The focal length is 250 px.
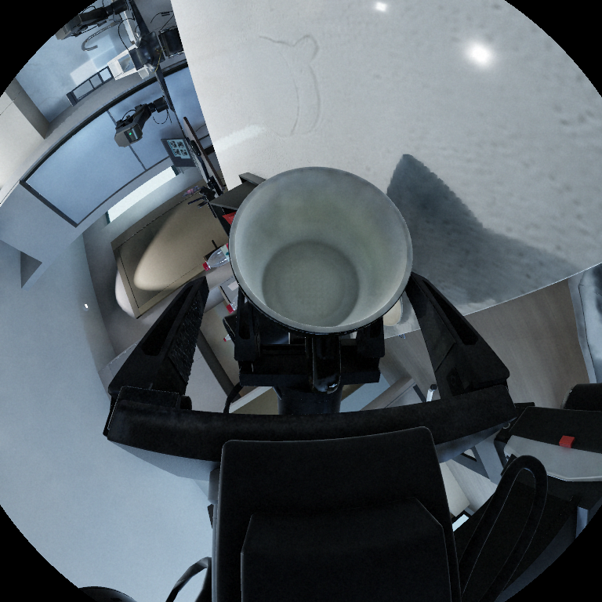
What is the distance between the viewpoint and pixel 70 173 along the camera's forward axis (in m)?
0.966

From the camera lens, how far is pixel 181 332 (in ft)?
0.284

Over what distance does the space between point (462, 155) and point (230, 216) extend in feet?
1.048

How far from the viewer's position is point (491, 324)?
3.543 feet

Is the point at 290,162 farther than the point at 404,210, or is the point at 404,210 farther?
the point at 290,162

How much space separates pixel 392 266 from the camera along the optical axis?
5.16 inches

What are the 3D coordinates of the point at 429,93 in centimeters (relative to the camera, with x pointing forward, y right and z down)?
(7.7, 6.0, -9.7)

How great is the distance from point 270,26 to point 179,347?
236 mm

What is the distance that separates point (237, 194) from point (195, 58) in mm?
275

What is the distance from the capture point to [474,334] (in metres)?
0.080

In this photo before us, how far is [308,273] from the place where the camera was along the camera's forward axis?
19.6cm

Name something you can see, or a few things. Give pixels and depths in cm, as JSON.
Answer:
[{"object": "cup", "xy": [340, 261], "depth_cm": 19.4}]

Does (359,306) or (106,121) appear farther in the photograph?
(106,121)

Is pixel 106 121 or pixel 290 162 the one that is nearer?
pixel 290 162

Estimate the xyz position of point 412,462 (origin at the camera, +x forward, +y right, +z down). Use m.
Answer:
(0.033, 0.019, 0.027)

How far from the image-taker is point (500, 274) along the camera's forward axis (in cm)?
10.6

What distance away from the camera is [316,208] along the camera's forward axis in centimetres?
15.4

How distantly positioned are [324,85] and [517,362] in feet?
5.035
